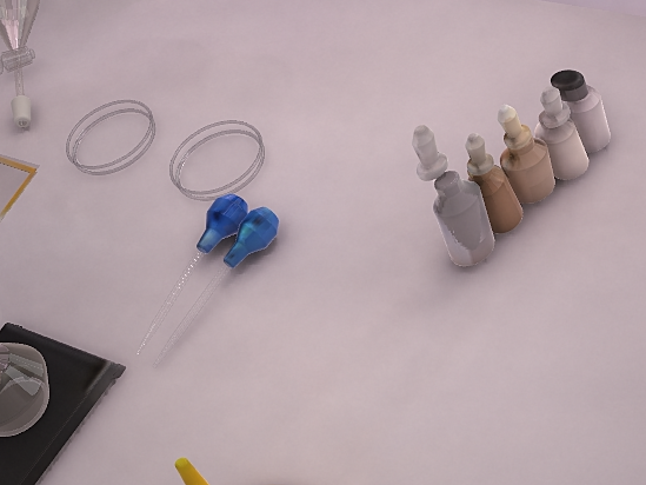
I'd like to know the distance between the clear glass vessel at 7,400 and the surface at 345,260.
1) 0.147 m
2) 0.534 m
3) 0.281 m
3) 0.281 m
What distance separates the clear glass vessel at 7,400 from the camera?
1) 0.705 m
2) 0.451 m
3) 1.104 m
3) 1.104 m
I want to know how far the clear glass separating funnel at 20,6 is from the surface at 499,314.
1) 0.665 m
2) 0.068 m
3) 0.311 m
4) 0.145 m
1) 0.665 m
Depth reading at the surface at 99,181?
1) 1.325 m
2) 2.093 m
1) 1.325 m
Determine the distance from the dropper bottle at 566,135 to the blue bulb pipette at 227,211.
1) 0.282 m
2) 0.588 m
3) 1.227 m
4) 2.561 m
1) 0.282 m
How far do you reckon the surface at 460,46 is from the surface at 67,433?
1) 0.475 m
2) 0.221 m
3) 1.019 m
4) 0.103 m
1) 0.475 m
